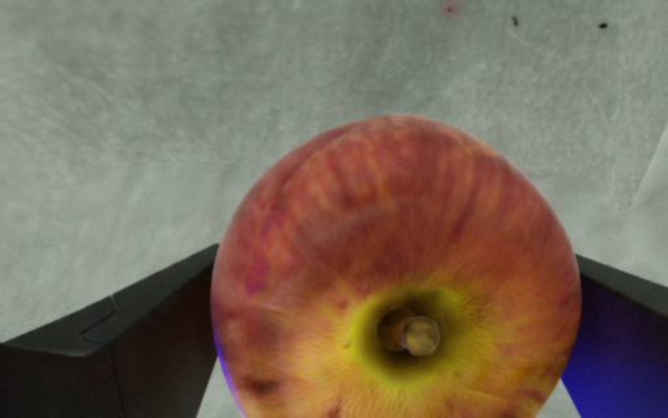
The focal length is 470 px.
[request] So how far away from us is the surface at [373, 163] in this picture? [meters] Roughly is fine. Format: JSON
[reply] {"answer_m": 0.07}
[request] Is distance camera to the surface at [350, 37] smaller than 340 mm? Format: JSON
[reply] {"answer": true}
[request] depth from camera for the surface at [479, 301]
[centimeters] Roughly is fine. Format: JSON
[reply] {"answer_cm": 7}
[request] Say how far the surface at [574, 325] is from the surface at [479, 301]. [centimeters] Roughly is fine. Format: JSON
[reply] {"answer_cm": 2}
